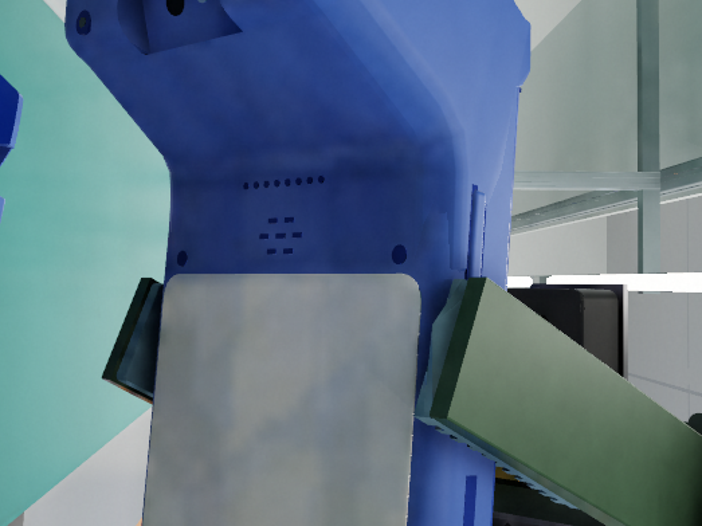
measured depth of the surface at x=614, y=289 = 0.276 m
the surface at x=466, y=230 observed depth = 0.186 m
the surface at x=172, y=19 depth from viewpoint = 0.198 m
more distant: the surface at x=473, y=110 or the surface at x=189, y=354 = the surface at x=189, y=354
